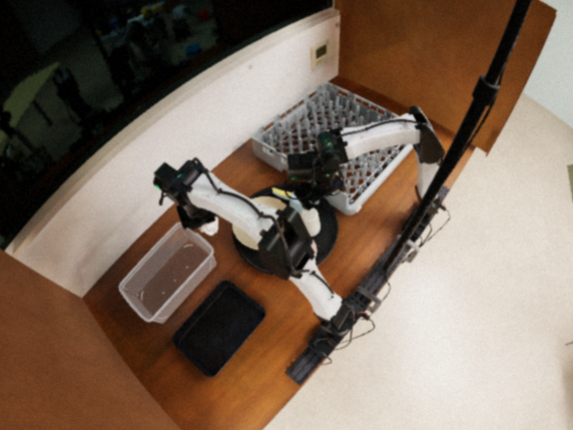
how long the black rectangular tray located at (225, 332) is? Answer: About 27 centimetres, I think.
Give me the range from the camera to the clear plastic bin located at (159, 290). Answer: 101 centimetres.
